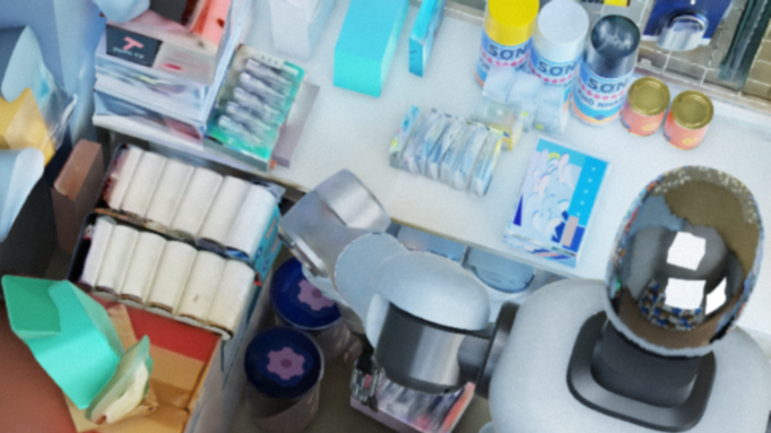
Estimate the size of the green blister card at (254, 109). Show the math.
Real size ≈ 14.6 cm
Opposite edges: (236, 159), (275, 57)
Apparent size = sqrt((275 - 236)^2 + (159 - 57)^2) = 109 px
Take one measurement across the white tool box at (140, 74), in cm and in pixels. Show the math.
Real size ≈ 16.0 cm
Opposite edges: (96, 48), (202, 110)
Apparent size = sqrt((202 - 96)^2 + (110 - 48)^2) = 123 px
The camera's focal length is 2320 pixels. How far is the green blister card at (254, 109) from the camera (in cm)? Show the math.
Distance from the camera = focal length * real size / apparent size = 2320 * 14.6 / 109 = 310.8 cm
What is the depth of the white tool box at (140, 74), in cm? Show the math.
Distance from the camera = focal length * real size / apparent size = 2320 * 16.0 / 123 = 301.8 cm
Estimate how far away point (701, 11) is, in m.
2.66
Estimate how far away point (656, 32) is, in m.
2.71
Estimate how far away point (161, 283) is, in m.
2.91
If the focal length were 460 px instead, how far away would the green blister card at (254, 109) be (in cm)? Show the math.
Distance from the camera = focal length * real size / apparent size = 460 * 14.6 / 109 = 61.6 cm
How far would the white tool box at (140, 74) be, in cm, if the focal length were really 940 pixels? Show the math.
Distance from the camera = focal length * real size / apparent size = 940 * 16.0 / 123 = 122.3 cm
